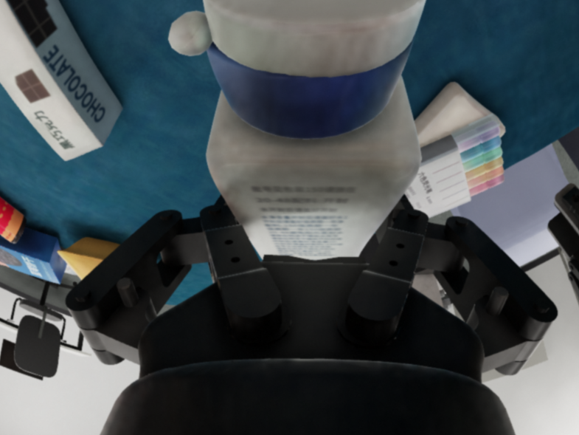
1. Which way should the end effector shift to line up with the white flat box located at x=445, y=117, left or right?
Right, no doubt.
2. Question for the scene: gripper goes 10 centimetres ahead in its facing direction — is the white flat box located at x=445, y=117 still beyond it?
no
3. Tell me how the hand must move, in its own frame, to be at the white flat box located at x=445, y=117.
The gripper should go 10.3 centimetres right, 2.9 centimetres up and 8.4 centimetres forward.
